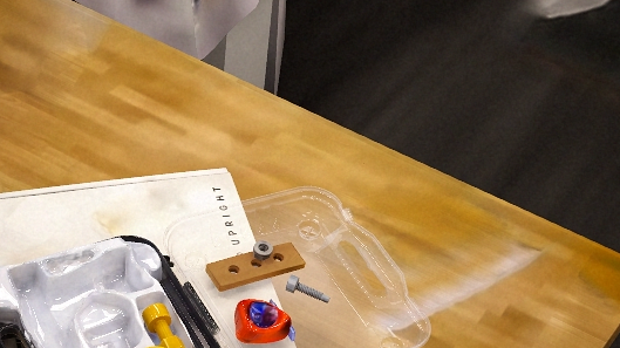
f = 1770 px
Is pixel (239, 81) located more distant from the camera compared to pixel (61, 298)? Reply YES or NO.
YES
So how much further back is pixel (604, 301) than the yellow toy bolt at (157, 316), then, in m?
~0.34 metres
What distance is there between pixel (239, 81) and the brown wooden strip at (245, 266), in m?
~0.54 metres
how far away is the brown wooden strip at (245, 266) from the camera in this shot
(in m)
~2.10 metres
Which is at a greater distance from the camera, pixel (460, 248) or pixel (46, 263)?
Pixel (460, 248)
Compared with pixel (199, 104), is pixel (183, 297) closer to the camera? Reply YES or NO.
YES
